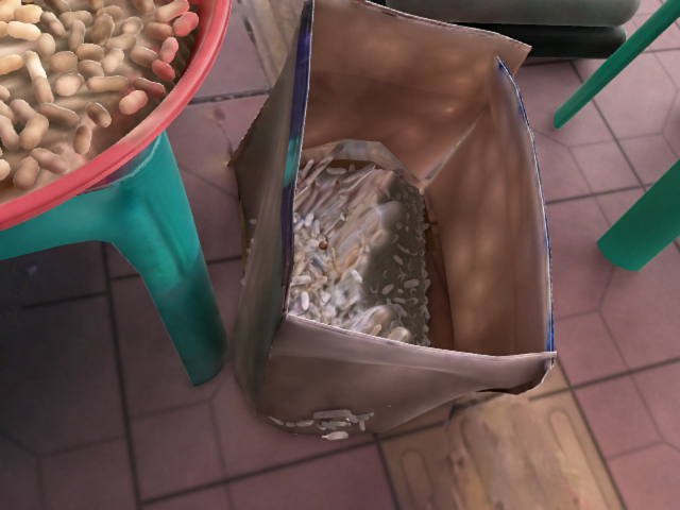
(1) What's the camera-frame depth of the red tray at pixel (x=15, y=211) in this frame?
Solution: 0.380 meters
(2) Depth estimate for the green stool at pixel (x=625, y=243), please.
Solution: 1.003 meters
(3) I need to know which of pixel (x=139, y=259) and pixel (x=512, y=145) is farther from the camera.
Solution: pixel (x=512, y=145)
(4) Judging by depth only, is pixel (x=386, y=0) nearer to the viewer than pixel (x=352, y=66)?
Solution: no
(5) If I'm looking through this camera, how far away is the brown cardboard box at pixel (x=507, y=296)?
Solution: 0.774 meters
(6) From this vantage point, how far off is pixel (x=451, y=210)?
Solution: 0.978 meters
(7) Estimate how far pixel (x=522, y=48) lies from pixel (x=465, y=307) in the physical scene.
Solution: 0.355 meters
